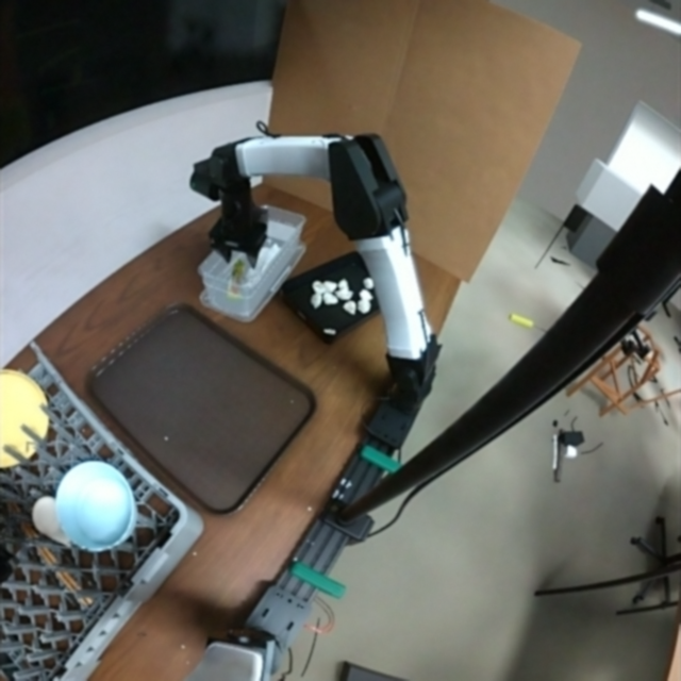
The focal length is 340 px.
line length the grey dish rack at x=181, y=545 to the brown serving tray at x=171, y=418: 23.4 centimetres
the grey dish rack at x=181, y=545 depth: 38.9 centimetres
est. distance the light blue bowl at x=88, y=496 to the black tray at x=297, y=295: 60.8 centimetres
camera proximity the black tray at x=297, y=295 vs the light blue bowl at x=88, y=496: The light blue bowl
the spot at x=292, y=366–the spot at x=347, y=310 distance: 20.5 centimetres
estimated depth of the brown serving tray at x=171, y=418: 54.9 centimetres
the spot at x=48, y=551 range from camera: 32.4 centimetres
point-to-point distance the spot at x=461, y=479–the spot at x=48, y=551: 147.5 centimetres
